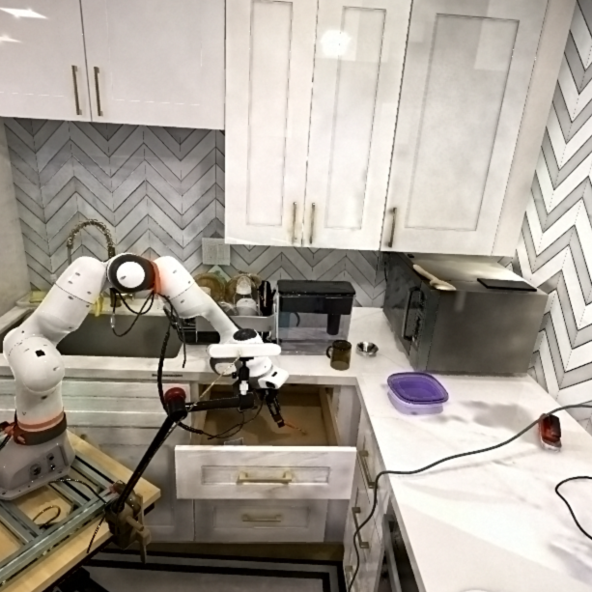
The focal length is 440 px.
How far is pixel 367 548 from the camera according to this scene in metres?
1.366

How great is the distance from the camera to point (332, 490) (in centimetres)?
133.5

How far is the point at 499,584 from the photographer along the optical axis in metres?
0.868

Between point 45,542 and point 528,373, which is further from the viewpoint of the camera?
point 528,373

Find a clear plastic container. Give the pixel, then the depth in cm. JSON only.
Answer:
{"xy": [312, 333], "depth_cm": 164.4}

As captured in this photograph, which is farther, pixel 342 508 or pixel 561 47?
pixel 342 508

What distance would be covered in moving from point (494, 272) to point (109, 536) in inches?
60.24

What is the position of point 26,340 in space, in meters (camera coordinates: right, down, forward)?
(-0.690, 0.113, 1.133)

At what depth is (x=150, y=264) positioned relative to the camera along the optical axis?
119.0cm

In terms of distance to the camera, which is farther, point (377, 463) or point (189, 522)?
point (189, 522)

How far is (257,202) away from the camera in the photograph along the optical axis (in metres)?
1.643

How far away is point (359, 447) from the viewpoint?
1.505m

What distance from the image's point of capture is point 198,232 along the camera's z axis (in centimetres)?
199.4

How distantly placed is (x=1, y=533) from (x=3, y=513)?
4.7cm

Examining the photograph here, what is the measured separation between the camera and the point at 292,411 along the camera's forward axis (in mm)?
1680

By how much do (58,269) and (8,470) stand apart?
110.3 centimetres

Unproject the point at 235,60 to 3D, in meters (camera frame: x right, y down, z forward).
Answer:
(-0.202, -0.780, 1.465)

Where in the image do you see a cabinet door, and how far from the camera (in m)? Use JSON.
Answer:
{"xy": [463, 123], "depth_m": 1.579}

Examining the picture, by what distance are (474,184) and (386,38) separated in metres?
0.603
